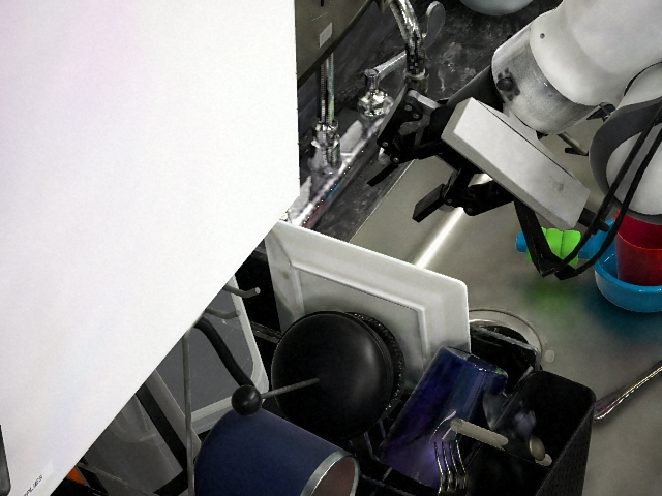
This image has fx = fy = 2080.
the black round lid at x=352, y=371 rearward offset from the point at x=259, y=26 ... 1.3 ft.
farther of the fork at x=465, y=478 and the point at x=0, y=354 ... The fork at x=465, y=478.
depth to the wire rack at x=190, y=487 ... 5.0 ft.
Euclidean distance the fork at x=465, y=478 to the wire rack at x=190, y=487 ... 0.7 ft.
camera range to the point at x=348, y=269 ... 5.5 ft.
